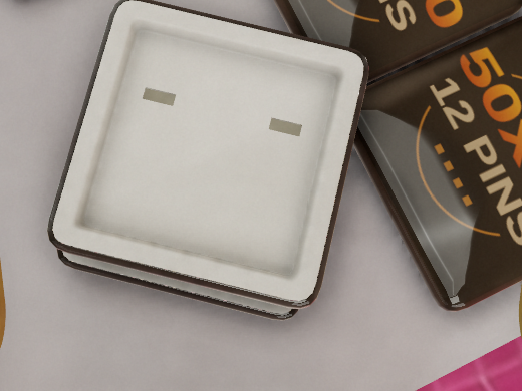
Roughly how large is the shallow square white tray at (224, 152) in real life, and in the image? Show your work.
Physical size ≈ 5.0 cm
Edge pixels: (78, 119), (344, 183)
Size in pixels = √((344 − 78)² + (183 − 119)²) = 274 px
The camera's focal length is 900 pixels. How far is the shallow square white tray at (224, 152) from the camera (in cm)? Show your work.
Depth = focal length × physical size / size in pixels = 900 × 5.0 / 274 = 16.4 cm
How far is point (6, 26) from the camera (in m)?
0.196
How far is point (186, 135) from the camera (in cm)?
16.8
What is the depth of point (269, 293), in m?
0.159
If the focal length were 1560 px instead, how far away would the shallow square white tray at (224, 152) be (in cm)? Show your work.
Depth = focal length × physical size / size in pixels = 1560 × 5.0 / 274 = 28.5 cm
